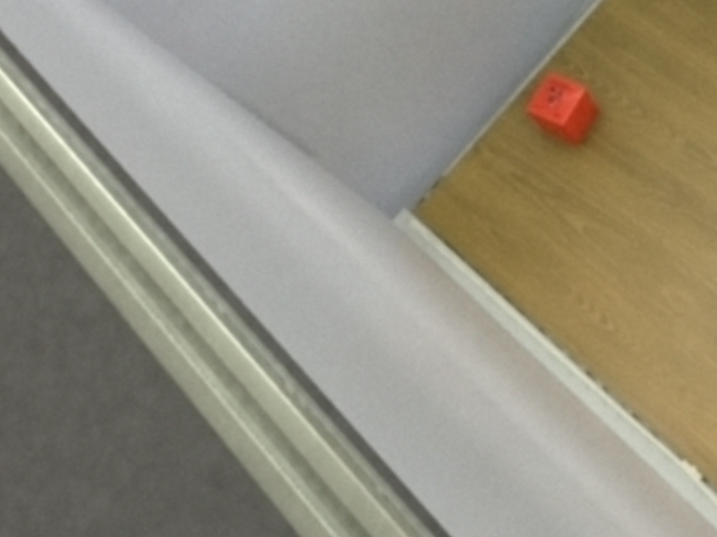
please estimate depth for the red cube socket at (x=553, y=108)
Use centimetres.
166 centimeters
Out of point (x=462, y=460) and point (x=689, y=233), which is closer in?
point (x=462, y=460)
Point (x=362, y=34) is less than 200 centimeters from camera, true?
yes
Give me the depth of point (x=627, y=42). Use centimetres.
171 centimeters
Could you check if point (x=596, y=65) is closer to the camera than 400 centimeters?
yes
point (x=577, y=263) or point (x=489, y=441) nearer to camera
point (x=489, y=441)
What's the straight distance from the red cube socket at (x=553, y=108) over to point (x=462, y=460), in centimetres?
109 centimeters
